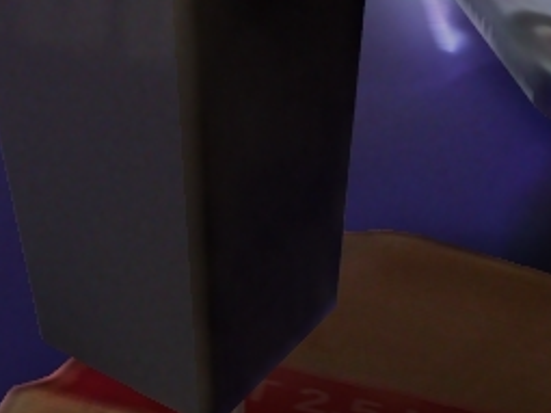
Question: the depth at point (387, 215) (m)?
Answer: 0.275 m

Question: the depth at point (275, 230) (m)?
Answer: 0.070 m

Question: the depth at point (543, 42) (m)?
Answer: 0.337 m

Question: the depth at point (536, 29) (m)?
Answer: 0.346 m

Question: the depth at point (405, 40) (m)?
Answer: 0.377 m

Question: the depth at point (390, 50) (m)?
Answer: 0.369 m

